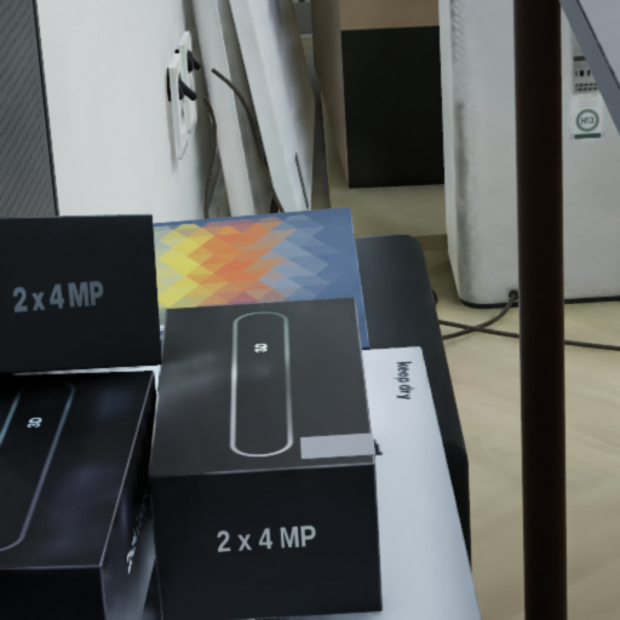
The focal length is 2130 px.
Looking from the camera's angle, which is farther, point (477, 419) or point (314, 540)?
point (477, 419)

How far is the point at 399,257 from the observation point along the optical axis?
61.88 inches

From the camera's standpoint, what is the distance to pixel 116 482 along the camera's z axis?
3.062ft

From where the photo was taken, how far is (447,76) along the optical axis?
2734mm

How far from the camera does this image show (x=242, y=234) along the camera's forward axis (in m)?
1.51

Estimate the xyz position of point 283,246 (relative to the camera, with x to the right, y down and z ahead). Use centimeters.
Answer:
(-1.8, -4.4, 148.4)

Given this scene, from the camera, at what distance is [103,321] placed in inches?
40.99

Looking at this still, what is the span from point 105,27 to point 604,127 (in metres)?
0.76

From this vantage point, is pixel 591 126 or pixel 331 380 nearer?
pixel 331 380

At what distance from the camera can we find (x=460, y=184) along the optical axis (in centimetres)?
269.7

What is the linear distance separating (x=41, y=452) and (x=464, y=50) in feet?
5.67

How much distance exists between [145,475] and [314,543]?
98 millimetres

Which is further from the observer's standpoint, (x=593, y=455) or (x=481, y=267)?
(x=481, y=267)

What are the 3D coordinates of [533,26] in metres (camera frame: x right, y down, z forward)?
(0.183, -0.233, 1.744)

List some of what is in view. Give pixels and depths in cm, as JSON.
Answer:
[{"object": "black box", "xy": [283, 538], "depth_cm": 95.0}]

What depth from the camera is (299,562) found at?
3.132 feet

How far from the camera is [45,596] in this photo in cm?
87.0

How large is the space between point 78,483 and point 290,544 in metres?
0.10
